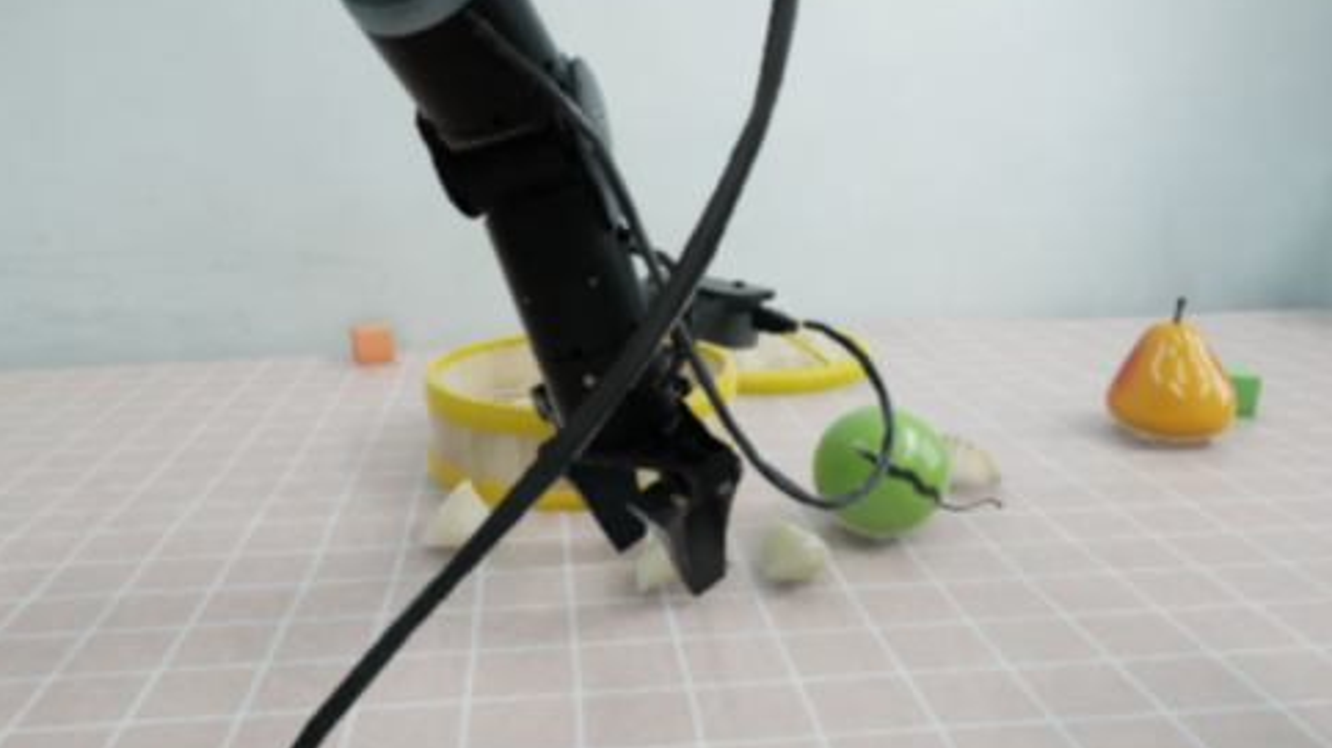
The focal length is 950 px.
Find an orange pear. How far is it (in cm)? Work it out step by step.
Position in the image: (1178, 374)
Endpoints: (1137, 339), (1195, 441)
Size in pixels = √((1195 − 1137)² + (441 − 339)²) = 117 px
Actual size ≈ 8.0 cm
Distance = focal length × actual size / size in pixels = 950 × 8.0 / 117 = 65.0 cm
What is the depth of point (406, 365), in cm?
92.9
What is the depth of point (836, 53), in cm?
95.1
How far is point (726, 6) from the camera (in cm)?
92.6
